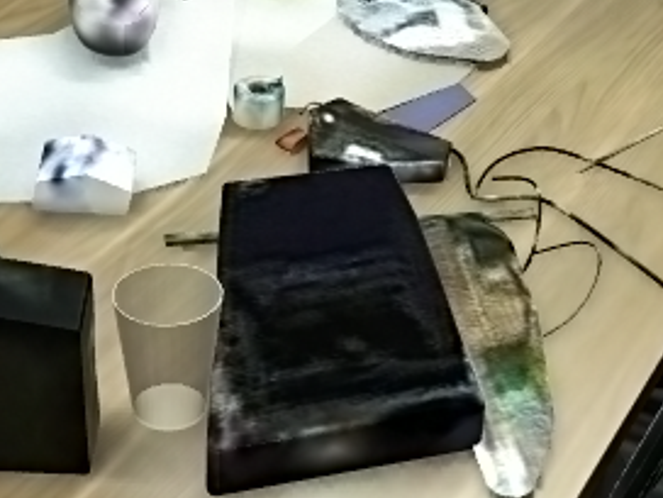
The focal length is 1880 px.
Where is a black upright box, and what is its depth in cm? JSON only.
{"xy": [40, 318], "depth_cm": 137.9}
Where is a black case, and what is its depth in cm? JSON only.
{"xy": [303, 321], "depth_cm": 156.8}
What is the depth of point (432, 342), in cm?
155.9
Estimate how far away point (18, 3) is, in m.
2.127
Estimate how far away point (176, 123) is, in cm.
192.1
